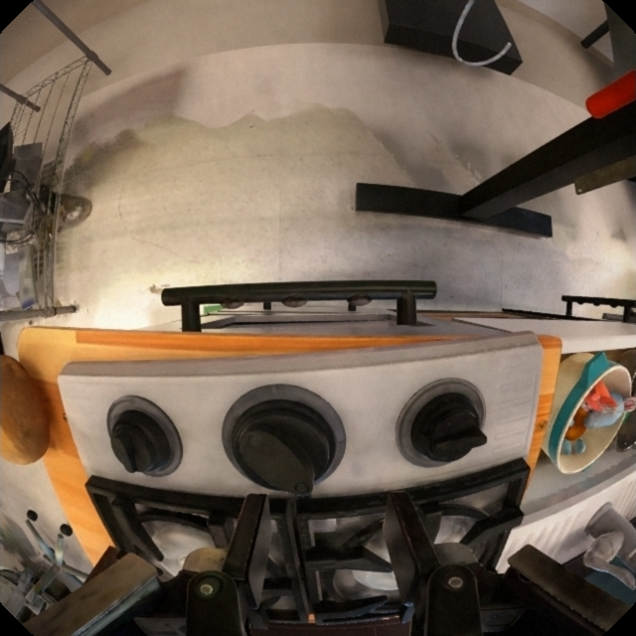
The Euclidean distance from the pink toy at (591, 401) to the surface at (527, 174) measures 15.2 inches.
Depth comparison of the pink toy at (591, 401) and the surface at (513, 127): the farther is the surface at (513, 127).
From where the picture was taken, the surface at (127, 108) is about 25.5 inches away.
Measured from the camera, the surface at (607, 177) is 5.7 inches away.
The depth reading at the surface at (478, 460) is 5.3 inches.
